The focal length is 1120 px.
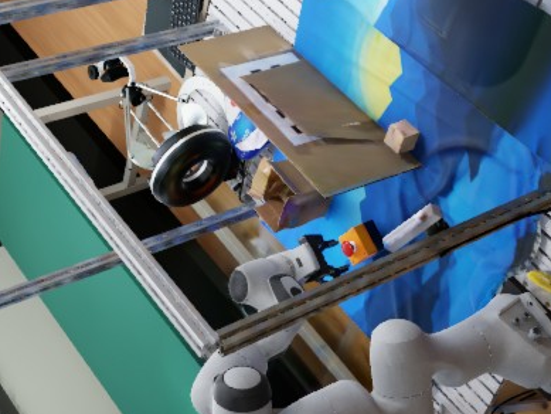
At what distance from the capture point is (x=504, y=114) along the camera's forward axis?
2.17 m

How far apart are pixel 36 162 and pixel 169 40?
55.55 inches

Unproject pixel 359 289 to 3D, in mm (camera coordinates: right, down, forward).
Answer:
(133, 132, 1809)

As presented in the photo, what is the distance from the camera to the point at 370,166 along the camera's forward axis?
243.5 cm

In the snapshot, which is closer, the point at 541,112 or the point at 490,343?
the point at 541,112

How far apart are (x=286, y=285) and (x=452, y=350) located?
385mm

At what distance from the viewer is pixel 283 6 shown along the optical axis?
2.70 m

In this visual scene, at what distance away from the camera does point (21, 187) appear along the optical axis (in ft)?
13.93

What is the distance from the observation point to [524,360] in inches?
88.89

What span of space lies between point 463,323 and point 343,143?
478 mm

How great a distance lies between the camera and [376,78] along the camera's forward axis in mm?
2521

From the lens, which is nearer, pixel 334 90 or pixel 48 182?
pixel 334 90

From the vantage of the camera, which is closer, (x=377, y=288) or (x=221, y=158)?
(x=377, y=288)

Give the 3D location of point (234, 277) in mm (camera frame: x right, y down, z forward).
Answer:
(-88, 149, 2397)

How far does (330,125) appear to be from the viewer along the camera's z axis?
2490mm

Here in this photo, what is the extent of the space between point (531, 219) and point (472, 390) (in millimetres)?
501

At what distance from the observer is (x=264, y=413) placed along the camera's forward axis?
201.7cm
